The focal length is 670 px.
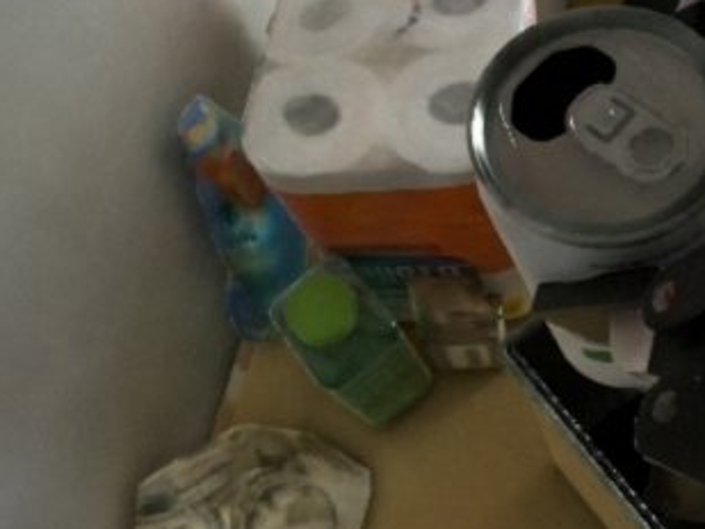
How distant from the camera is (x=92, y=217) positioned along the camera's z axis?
1.748ft

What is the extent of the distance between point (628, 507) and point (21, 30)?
47.7 centimetres

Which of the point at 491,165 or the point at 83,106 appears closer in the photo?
the point at 491,165

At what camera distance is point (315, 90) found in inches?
19.39

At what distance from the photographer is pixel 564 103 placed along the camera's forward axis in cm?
14.5

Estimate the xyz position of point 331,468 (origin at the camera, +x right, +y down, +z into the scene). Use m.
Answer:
(-0.023, 0.200, 0.639)

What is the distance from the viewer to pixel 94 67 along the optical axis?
501 millimetres

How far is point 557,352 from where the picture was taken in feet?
1.158

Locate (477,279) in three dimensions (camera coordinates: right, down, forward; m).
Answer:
(0.109, 0.013, 0.576)

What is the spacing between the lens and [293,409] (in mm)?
706

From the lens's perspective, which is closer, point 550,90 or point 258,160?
point 550,90

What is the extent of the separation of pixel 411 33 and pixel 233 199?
250 mm

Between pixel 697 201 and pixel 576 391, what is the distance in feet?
1.202

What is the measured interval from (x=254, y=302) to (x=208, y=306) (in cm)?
5.6

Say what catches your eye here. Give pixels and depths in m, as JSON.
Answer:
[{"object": "can", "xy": [571, 197], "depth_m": 0.117}, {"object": "small brown cardboard box", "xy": [464, 308], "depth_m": 0.565}, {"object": "green bottle", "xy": [393, 379], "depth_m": 0.594}, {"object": "cream cloth bag", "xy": [231, 527], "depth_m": 0.575}]

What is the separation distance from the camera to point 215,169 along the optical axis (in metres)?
0.620

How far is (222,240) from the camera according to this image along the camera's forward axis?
2.140ft

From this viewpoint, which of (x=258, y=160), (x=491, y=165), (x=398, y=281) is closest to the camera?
(x=491, y=165)
